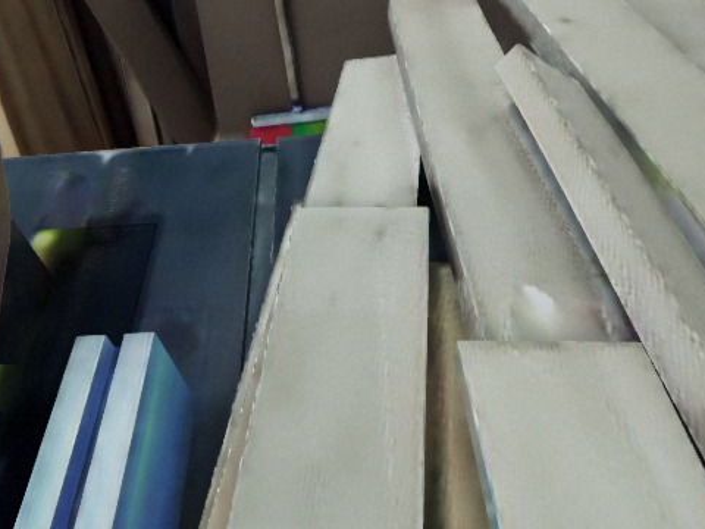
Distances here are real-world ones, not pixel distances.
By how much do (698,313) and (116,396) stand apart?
199 millimetres

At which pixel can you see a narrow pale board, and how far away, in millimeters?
[608, 185], 209 millimeters

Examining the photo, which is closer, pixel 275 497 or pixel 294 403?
pixel 275 497

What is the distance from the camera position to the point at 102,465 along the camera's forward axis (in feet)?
0.515

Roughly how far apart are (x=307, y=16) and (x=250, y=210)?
1247 millimetres

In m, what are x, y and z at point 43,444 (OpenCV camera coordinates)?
(-0.100, 0.058, 0.161)

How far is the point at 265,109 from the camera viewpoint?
1.540m

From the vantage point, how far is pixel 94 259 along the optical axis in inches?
11.49

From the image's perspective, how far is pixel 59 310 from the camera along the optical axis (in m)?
0.269

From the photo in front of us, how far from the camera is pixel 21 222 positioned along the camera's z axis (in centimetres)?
31.4

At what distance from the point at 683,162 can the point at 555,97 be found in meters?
0.067

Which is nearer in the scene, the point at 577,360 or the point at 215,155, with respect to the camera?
the point at 577,360

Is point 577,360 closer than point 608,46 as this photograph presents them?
Yes

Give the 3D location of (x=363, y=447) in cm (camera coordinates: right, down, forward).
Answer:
(0.4, 6.2, 17.7)

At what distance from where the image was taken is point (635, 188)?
232 mm

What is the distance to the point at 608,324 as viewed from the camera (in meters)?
0.202

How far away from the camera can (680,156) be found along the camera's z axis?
254 mm

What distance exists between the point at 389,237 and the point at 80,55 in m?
1.514

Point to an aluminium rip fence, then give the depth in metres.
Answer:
[105, 393], 0.182 metres
